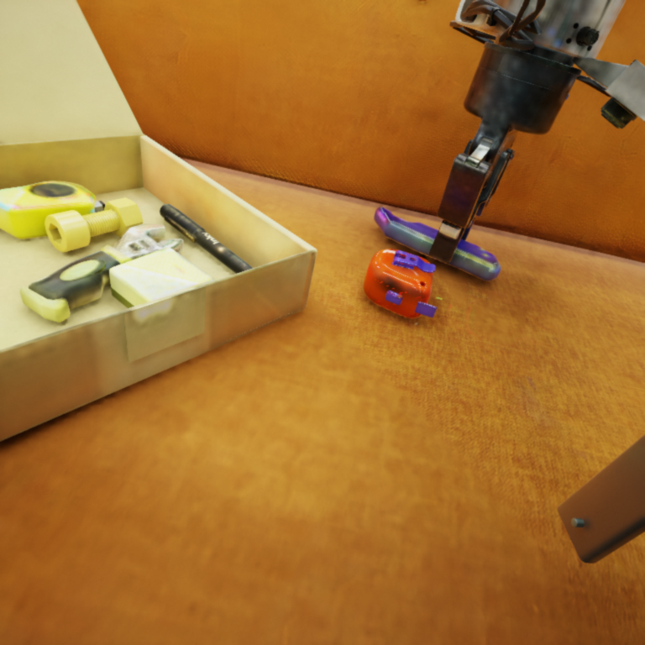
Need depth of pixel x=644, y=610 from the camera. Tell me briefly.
The depth of pixel x=644, y=610 is 223 millimeters.
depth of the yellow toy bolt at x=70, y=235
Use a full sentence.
The camera is separated from the yellow toy bolt at x=70, y=235 by 330 millimeters.
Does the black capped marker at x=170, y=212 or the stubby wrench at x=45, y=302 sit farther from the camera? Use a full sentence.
Between the stubby wrench at x=45, y=302 and the black capped marker at x=170, y=212, the one that lies farther from the camera is the black capped marker.
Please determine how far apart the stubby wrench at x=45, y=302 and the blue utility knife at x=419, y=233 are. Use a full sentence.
A string stretched from the stubby wrench at x=45, y=302 to the blue utility knife at x=419, y=233 would measure 323 millimeters.
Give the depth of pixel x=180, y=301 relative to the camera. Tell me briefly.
Along the camera's viewing axis, pixel x=180, y=301 is 250 millimeters out.
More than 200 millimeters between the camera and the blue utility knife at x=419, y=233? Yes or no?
yes
